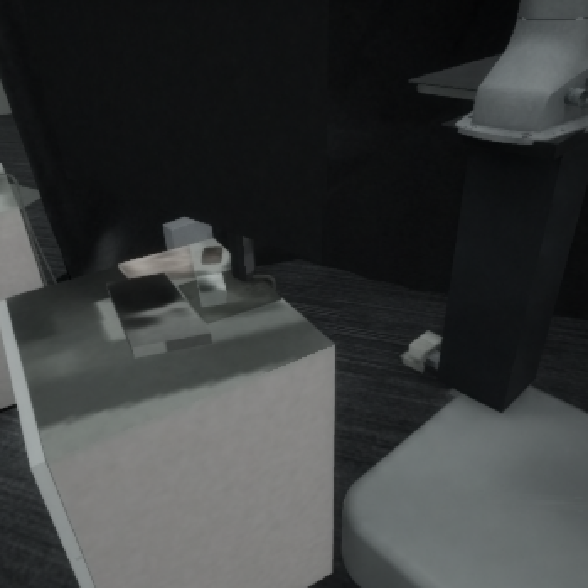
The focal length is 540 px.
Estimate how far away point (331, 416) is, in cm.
77.9
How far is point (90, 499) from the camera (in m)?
0.629
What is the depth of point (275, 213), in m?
0.652
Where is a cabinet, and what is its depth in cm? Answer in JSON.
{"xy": [197, 462], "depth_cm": 68.8}
